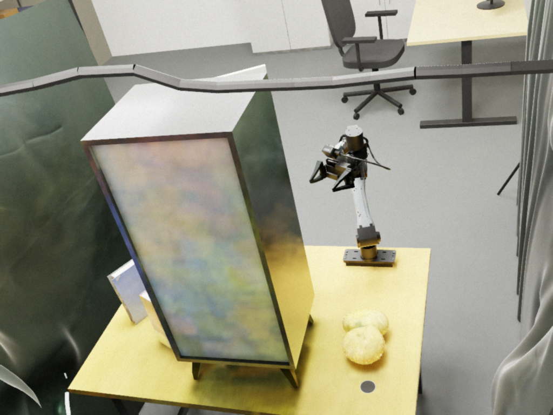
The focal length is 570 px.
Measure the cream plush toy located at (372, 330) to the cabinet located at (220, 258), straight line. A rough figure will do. 0.6m
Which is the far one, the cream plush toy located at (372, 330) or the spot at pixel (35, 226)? The spot at pixel (35, 226)
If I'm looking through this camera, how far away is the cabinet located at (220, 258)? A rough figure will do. 1.5m
